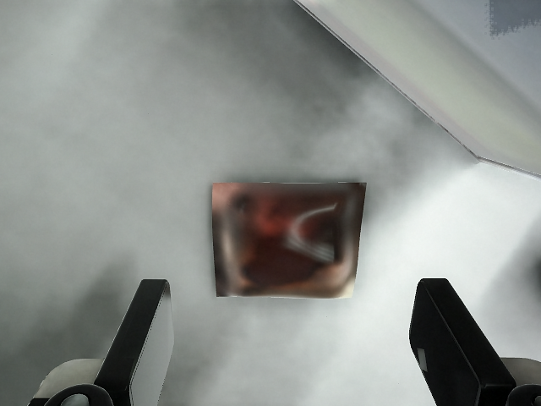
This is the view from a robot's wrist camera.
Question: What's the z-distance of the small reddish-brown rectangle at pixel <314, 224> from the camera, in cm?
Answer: Somewhere near 16.0 cm.

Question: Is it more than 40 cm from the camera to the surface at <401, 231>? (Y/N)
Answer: N

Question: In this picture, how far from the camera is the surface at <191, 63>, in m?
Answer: The camera is 0.162 m from the surface at <191, 63>.

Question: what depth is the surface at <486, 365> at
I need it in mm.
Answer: 90 mm or so.

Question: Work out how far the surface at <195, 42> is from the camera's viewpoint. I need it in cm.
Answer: I'd say 16.0 cm.

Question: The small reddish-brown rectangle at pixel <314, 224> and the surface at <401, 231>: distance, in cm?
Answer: Roughly 4.0 cm in a straight line.

